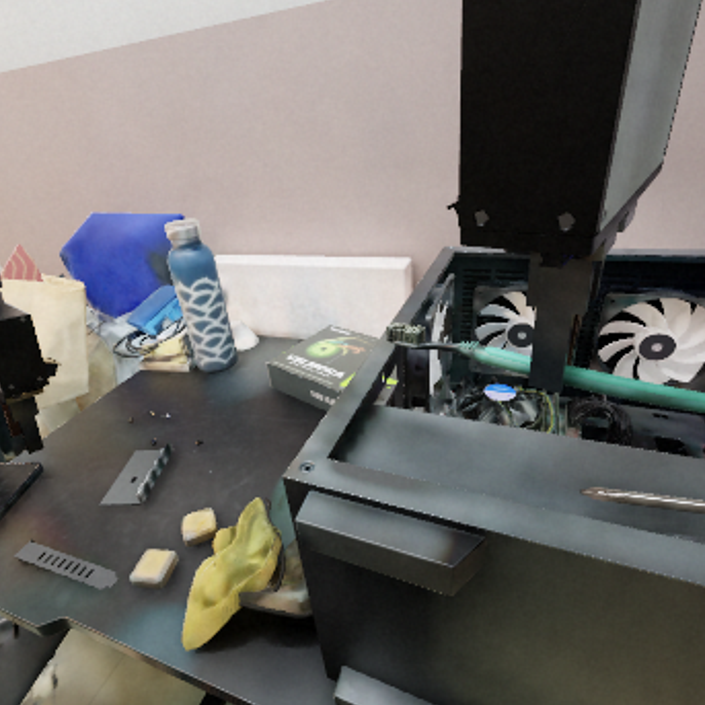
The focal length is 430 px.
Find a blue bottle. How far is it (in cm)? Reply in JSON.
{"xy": [206, 338], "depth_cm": 70.3}
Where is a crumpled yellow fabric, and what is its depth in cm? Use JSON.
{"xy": [241, 558], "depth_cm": 35.7}
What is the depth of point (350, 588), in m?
0.247
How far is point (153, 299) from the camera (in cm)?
80.8
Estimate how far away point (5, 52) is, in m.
0.814
